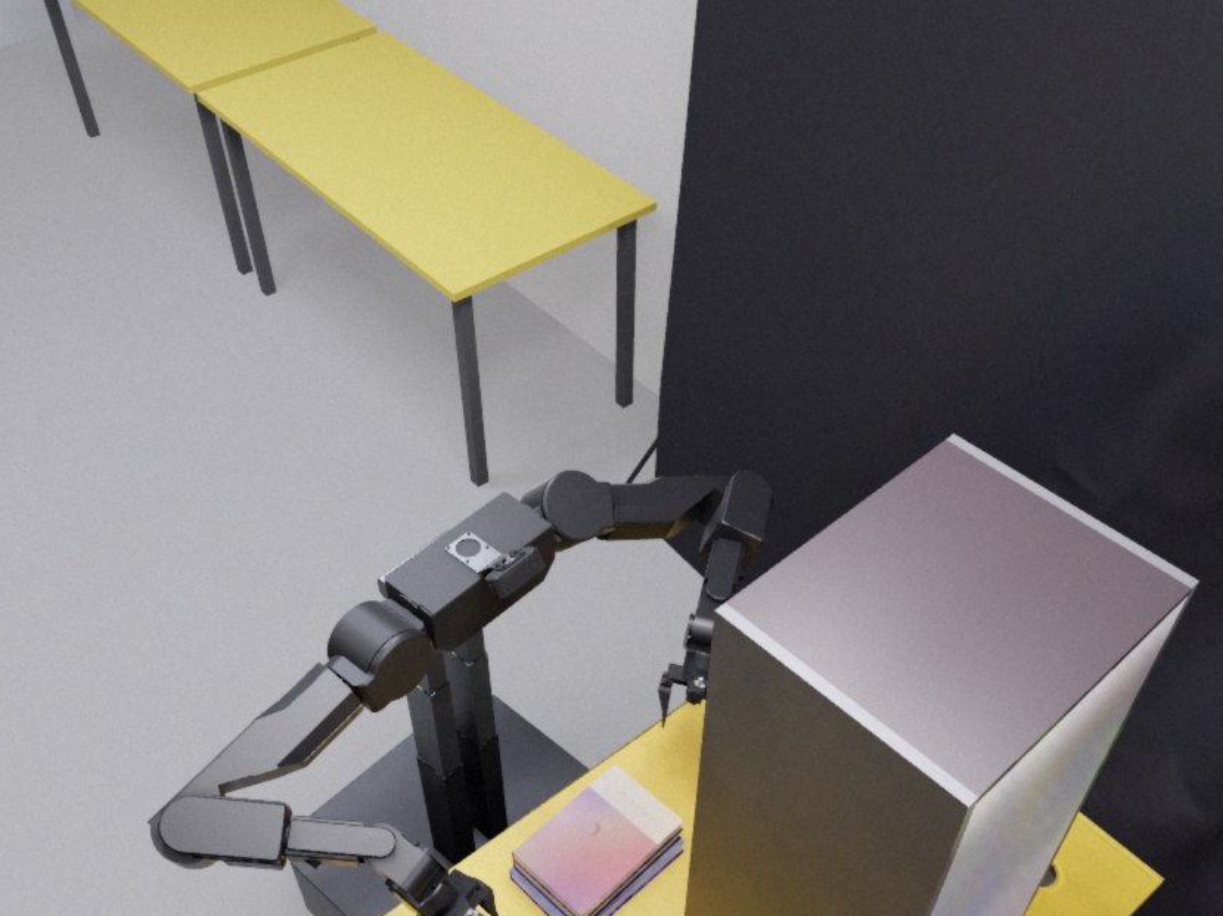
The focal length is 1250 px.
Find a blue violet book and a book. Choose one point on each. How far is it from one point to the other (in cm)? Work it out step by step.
Blue violet book: at (527, 888), depth ~ 206.6 cm
Book: at (599, 826), depth ~ 206.4 cm
Gap in the image plane ~ 15.7 cm
Depth gap = 206.6 - 206.4 = 0.2 cm
Distance = sqrt(gap in the image plane**2 + depth gap**2) = sqrt(15.7**2 + 0.2**2) = 15.7 cm
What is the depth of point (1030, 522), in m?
1.357
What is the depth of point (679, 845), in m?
2.108
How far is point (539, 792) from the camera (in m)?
2.803
